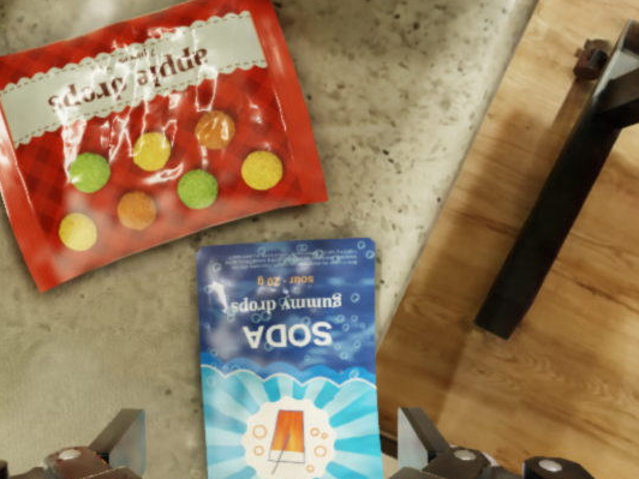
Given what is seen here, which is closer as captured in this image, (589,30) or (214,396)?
(214,396)

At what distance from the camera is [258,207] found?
0.222 metres

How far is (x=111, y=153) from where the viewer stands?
0.211 m

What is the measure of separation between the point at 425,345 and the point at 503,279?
0.234 meters

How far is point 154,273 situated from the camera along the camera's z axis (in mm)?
231

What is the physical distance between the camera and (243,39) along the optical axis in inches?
8.62

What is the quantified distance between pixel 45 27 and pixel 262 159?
0.118 m

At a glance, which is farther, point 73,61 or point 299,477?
point 299,477

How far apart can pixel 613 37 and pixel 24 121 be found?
1.254 m

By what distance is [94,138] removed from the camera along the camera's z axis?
0.687ft

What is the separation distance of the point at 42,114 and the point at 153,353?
0.114 metres

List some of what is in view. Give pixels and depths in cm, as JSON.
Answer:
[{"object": "blue sachet", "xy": [262, 372], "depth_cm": 22.8}, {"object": "red sachet", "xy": [179, 135], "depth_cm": 21.2}]

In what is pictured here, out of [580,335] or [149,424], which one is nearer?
[149,424]

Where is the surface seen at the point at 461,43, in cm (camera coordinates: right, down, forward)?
(6.4, -8.9, 24.0)

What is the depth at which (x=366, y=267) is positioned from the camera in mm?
232

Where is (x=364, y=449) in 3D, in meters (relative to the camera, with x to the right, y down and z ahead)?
(0.020, 0.096, 0.236)

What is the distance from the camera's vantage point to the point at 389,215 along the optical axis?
239 mm

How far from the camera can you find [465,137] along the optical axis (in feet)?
0.796
